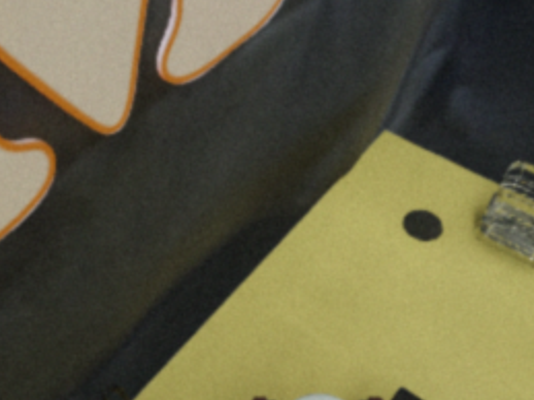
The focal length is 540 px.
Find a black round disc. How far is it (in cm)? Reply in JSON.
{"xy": [423, 229], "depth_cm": 78.8}
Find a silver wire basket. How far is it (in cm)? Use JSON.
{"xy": [522, 252], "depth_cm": 76.6}
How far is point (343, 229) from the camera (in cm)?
78.3
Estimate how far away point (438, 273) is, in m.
0.74
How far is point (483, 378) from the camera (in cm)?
65.1
